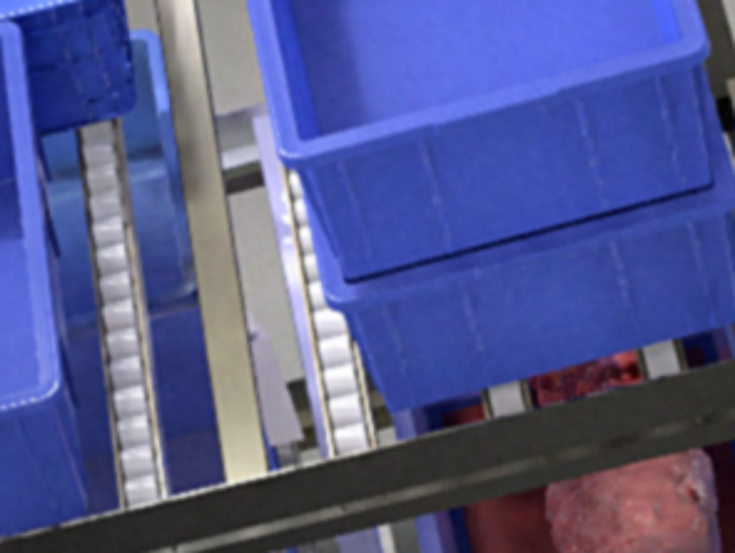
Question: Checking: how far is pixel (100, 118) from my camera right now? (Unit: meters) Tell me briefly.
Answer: About 3.98 meters.

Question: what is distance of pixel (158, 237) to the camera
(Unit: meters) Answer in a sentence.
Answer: I'd say 4.66 meters.

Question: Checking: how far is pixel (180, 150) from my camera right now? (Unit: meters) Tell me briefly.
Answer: About 3.99 meters from the camera.

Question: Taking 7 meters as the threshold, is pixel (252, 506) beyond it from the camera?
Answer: Nope.

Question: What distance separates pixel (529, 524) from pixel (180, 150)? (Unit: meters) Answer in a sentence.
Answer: I'd say 0.57 meters.

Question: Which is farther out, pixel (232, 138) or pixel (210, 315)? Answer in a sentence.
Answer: It's pixel (232, 138).

